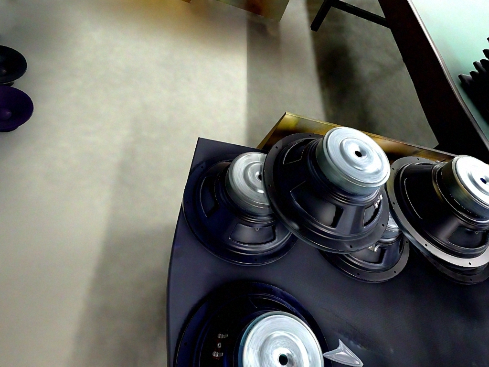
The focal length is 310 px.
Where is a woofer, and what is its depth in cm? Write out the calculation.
Position in the image: (309, 167)
Edges: (325, 133), (325, 251)
Apparent size = 251 - 133 = 118 px
True size ≈ 15.6 cm
Distance from the camera = focal length · true size / apparent size = 310 · 15.6 / 118 = 41.0 cm
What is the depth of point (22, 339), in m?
0.879
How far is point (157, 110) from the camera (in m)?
1.467
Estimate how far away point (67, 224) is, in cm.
107.6
